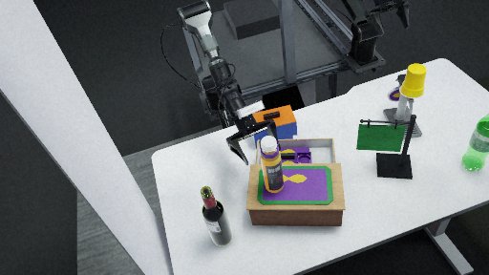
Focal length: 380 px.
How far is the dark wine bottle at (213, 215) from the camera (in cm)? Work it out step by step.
Actual size: about 6.0 cm
Opposite edges: (203, 219), (226, 212)
Size in the image = sqrt((226 - 203)^2 + (219 - 212)^2) = 24 px
Depth = focal length * actual size / size in the image = 380 * 6.0 / 24 = 95.0 cm
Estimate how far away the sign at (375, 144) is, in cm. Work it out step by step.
Actual size: about 14.4 cm
Opposite edges: (357, 143), (408, 146)
Size in the image = sqrt((408 - 357)^2 + (146 - 143)^2) = 51 px
Depth = focal length * actual size / size in the image = 380 * 14.4 / 51 = 107.3 cm
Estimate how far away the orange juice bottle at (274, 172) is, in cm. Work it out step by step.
Actual size: about 5.3 cm
Opposite edges: (262, 174), (282, 172)
Size in the image = sqrt((282 - 262)^2 + (174 - 172)^2) = 20 px
Depth = focal length * actual size / size in the image = 380 * 5.3 / 20 = 100.7 cm
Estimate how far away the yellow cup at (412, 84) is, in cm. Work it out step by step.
Actual size: about 10.0 cm
Opposite edges: (411, 98), (414, 64)
Size in the image = sqrt((414 - 411)^2 + (98 - 64)^2) = 34 px
Depth = focal length * actual size / size in the image = 380 * 10.0 / 34 = 111.8 cm
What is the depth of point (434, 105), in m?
1.332
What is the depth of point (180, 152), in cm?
134.8
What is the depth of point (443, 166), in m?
1.154
